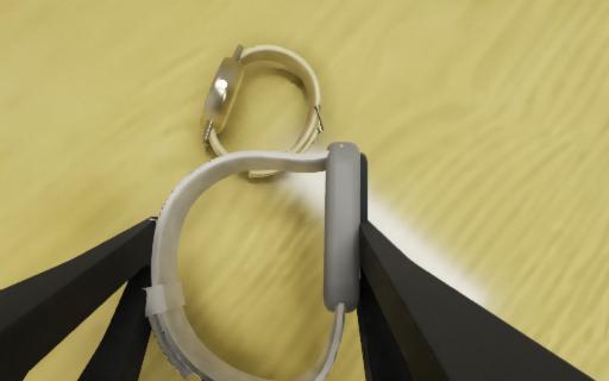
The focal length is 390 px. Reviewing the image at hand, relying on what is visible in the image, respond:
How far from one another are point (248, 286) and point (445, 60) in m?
0.136

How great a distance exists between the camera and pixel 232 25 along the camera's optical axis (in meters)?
0.185

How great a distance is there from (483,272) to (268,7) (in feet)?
0.507

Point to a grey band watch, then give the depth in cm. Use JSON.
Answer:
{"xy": [163, 292], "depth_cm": 10.7}

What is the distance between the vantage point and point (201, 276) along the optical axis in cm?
16.5

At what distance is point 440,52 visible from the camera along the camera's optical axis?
0.183 meters

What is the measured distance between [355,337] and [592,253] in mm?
109

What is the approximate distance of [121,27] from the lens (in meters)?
0.184

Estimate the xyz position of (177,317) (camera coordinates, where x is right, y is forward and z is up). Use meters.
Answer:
(-0.036, 0.113, -0.036)

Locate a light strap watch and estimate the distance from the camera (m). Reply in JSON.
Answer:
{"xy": [232, 70], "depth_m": 0.148}

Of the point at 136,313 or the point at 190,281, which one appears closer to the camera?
the point at 136,313

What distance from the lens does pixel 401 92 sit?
180 mm

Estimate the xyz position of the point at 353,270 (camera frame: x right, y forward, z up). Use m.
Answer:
(0.013, 0.104, -0.021)

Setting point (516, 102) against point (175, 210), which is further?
point (516, 102)

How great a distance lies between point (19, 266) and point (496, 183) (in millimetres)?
208

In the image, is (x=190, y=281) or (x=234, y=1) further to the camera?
(x=234, y=1)

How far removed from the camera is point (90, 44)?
0.182 metres

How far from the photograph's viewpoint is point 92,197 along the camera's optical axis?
0.170 m

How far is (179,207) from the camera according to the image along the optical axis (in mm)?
116
